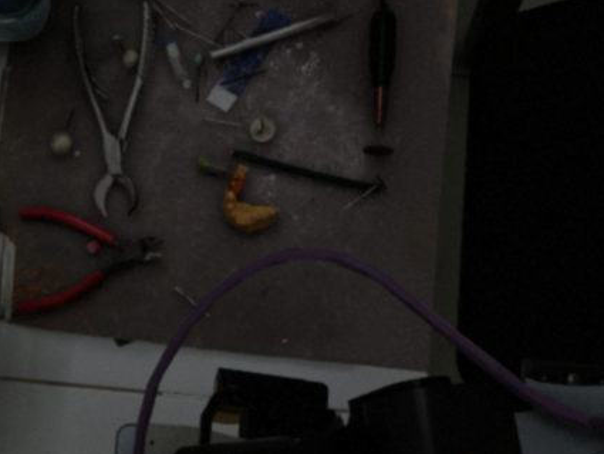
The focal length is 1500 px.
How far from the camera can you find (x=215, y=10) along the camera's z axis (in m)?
1.344

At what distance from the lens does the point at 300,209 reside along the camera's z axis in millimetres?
1301

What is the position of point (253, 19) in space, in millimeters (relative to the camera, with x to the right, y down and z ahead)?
(-43, -184, 1342)

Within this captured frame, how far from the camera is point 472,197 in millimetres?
1541

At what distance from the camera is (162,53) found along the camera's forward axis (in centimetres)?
133.3

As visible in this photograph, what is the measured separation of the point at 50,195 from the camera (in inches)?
51.12

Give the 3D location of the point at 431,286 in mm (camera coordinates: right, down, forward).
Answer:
(111, 51, 1287)

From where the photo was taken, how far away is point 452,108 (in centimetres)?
208.6

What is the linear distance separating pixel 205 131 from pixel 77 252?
154 millimetres

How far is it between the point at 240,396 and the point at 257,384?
102 millimetres

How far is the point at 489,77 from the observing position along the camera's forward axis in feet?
5.146

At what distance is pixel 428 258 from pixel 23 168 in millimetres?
361

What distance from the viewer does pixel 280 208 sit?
1301 mm

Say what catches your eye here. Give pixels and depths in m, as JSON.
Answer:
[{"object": "blue speckled strip", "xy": [243, 67], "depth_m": 1.329}, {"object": "yellow dental cast", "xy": [247, 219], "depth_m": 1.274}]
